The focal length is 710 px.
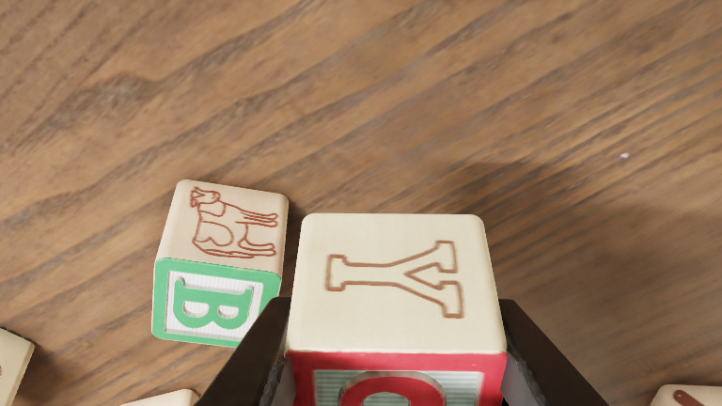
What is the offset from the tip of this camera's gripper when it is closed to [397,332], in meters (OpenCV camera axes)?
(0.000, -0.002, -0.020)

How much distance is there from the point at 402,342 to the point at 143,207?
0.400 ft

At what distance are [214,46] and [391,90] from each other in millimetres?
43

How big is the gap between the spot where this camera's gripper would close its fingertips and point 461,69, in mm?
77

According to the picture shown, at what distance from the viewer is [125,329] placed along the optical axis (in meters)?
0.229

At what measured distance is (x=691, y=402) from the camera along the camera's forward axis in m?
0.247

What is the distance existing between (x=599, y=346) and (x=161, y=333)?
0.144 m

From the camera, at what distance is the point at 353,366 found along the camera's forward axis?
0.095 metres

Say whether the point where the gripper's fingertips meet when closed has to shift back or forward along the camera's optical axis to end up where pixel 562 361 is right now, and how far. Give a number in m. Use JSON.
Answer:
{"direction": "back", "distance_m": 0.026}

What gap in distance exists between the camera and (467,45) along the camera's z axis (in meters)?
0.166

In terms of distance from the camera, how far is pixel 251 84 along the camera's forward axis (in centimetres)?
17.1

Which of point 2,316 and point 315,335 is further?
point 2,316

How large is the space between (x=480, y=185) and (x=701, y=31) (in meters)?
0.065

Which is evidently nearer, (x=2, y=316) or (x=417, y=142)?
(x=417, y=142)

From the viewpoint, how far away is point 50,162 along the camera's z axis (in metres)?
0.185

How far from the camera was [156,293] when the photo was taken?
0.174 metres

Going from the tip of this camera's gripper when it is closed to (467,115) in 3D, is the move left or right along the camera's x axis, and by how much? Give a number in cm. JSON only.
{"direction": "right", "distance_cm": 2.2}

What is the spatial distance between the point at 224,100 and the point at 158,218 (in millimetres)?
45

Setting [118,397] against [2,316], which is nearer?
[2,316]

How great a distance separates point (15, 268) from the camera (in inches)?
8.26

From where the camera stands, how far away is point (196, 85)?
171 mm

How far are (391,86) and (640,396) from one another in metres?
0.161

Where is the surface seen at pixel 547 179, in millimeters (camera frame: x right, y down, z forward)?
(50, -6, 192)

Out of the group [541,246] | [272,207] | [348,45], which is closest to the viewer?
[348,45]

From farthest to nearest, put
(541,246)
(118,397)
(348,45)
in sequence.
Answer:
(118,397) > (541,246) > (348,45)

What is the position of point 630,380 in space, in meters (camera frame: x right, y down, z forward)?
(0.095, 0.063, 0.252)

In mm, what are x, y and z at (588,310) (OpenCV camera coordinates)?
(72, 34, 227)
